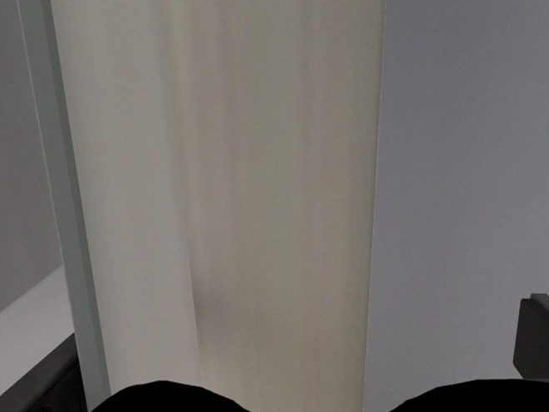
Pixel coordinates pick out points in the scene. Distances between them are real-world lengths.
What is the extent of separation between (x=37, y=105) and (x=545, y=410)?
68 mm

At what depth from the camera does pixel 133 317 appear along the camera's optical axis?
0.276 feet

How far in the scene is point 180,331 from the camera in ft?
0.37

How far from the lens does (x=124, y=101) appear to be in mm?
79

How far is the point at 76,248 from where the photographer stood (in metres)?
0.07

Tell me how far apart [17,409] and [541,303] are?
10.6 centimetres

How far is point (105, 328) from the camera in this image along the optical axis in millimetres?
74

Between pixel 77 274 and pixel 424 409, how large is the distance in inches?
2.56

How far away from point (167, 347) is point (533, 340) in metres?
0.09

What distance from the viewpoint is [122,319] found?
80mm

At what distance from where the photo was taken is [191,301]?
12.0 cm

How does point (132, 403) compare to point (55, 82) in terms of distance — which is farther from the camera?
point (55, 82)

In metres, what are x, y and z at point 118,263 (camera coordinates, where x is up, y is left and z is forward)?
(-0.010, 0.028, 0.078)

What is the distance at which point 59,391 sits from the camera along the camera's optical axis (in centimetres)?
7.4

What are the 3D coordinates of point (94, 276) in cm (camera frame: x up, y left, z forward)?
(-1.1, 2.8, 7.0)

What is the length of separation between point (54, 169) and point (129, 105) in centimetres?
2.2

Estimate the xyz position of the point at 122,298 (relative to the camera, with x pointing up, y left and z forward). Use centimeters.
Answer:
(-1.7, 2.7, 8.0)

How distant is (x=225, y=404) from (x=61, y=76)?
0.06 m

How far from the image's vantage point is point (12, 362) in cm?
38.6
